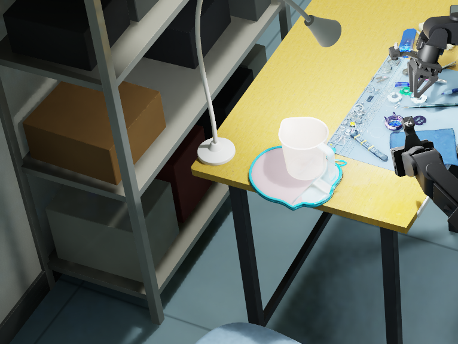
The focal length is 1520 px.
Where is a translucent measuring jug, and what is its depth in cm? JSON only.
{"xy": [307, 134], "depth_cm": 391.9}
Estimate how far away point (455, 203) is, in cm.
344.3
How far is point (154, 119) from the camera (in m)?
4.516
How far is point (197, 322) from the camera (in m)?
4.708
